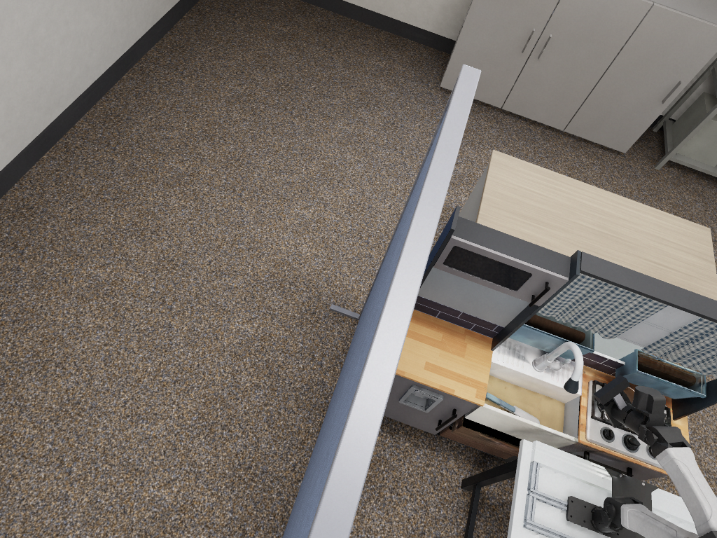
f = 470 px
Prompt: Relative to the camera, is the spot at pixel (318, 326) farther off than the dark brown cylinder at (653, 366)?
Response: yep

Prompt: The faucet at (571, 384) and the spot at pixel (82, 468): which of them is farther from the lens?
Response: As for the faucet at (571, 384) and the spot at pixel (82, 468), the farther away is the spot at pixel (82, 468).

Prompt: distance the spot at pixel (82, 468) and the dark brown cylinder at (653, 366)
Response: Between the spot at pixel (82, 468) and the dark brown cylinder at (653, 366), the distance is 6.5 feet.

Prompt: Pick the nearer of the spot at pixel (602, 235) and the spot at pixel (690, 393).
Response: Depth-wise, of the spot at pixel (602, 235) and the spot at pixel (690, 393), the nearer is the spot at pixel (690, 393).

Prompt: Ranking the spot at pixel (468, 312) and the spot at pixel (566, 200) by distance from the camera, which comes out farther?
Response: Between the spot at pixel (468, 312) and the spot at pixel (566, 200), the object deeper in the scene is the spot at pixel (566, 200).

